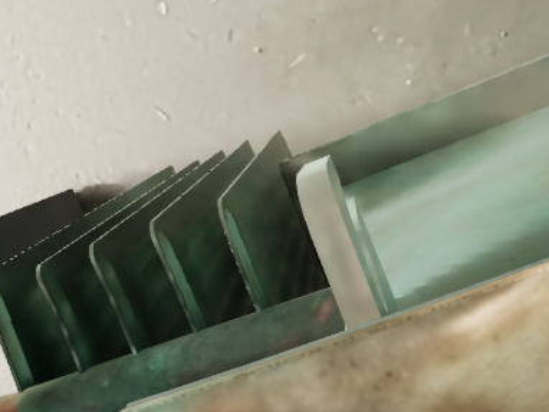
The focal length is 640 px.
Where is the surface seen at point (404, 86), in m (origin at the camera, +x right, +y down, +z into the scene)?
(0.235, -0.216, 1.145)

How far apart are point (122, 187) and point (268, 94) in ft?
1.093

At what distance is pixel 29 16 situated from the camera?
1.178 m

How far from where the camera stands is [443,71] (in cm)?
113.3

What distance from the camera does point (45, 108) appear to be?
121.1 cm

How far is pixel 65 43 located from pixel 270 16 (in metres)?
0.385

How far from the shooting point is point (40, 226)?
1.048 meters

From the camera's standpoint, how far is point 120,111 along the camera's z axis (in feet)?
3.937

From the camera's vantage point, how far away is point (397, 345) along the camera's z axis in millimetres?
151

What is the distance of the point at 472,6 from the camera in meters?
1.107

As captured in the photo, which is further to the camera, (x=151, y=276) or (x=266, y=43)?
(x=266, y=43)

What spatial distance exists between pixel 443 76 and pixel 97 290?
0.803m

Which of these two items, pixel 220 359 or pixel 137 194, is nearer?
pixel 220 359

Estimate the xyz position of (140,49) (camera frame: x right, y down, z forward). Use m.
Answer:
(-0.247, -0.288, 1.173)

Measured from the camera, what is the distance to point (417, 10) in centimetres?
111.6

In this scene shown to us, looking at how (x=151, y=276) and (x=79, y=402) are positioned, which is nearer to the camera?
(x=79, y=402)

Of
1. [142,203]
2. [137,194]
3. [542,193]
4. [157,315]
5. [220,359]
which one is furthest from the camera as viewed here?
[137,194]

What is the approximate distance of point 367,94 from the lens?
115.3 cm

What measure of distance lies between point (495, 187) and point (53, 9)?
1004 mm

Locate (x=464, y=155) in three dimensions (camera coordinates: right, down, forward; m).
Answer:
(0.163, -0.043, 0.542)

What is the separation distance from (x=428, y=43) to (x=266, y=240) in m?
0.703

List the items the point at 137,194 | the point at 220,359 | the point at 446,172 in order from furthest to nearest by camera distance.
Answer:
the point at 137,194 → the point at 446,172 → the point at 220,359

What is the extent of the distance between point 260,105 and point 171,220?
694 mm
